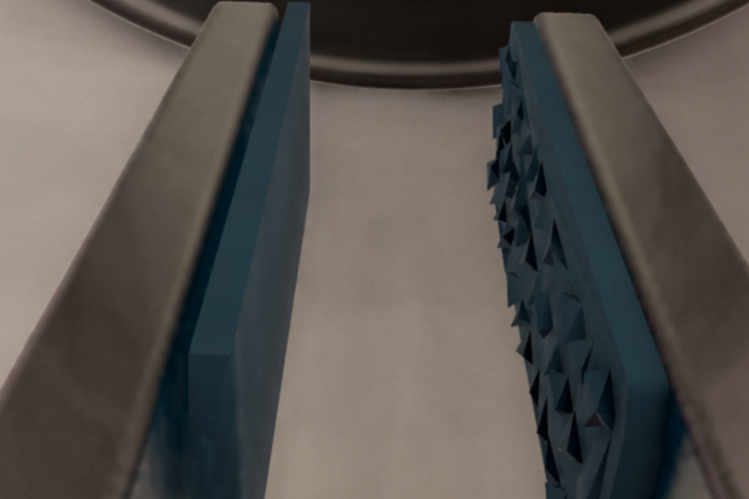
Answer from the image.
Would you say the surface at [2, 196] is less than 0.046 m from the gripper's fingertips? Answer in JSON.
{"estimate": false}
